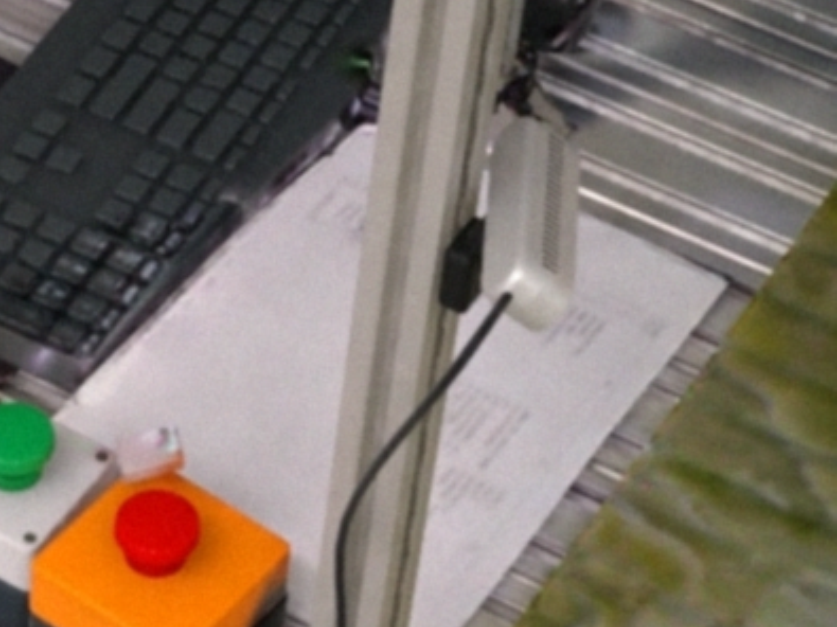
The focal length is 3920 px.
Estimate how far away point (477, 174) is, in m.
1.422
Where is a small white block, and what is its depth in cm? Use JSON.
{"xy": [162, 458], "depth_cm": 171.0}
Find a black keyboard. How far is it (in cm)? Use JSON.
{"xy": [282, 56], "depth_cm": 197.1}
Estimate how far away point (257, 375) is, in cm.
184.7
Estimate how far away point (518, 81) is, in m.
1.941
